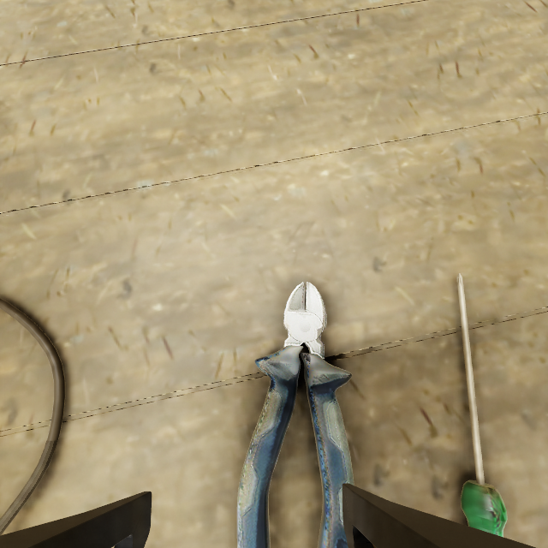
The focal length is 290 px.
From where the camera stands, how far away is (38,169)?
23.0cm

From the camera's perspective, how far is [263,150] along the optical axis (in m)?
0.23

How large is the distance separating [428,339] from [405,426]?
0.184 ft

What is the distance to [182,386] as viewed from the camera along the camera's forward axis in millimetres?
184

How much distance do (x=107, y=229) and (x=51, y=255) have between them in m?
0.04

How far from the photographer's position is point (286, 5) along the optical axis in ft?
0.93

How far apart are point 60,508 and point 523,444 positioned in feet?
0.89

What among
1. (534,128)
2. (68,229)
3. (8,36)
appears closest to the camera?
(68,229)

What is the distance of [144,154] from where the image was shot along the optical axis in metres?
0.23

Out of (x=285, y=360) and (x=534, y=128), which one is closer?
(x=285, y=360)

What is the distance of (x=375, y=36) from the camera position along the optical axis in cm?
27.1

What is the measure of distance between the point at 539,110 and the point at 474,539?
0.33 meters

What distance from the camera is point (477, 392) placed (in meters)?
0.18

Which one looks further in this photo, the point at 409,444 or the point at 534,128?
the point at 534,128

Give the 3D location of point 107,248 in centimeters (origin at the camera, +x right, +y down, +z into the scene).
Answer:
(-11.9, -1.8, 21.1)

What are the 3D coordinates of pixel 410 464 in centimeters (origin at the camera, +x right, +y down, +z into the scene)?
(8.0, 11.1, 17.2)

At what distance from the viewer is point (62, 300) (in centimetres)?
20.0

